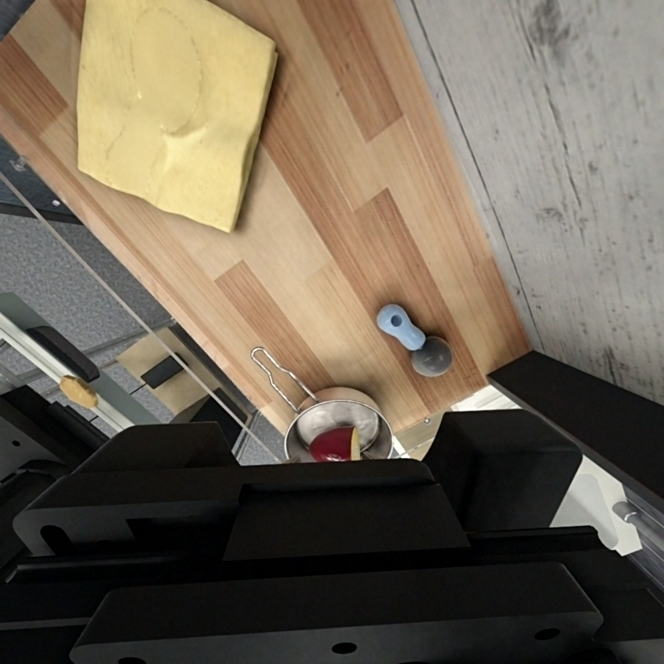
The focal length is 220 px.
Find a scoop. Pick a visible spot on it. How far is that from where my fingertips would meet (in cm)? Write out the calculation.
Where the fingertips would meet: at (331, 459), depth: about 14.3 cm
Scoop: at (393, 318), depth: about 18.9 cm
Forward = object depth - fingertip depth = 18.9 - 14.3 = 4.6 cm
Right of the fingertips: about 5.2 cm
Down from the fingertips: about -9.4 cm
Total distance = sqrt(forward^2 + right^2 + down^2) = sqrt(4.6^2 + 5.2^2 + (-9.4)^2) = 11.7 cm
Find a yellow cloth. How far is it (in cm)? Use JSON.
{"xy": [143, 80], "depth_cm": 13.3}
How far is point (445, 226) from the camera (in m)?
0.172
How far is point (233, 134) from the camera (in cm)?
14.2
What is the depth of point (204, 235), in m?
0.169
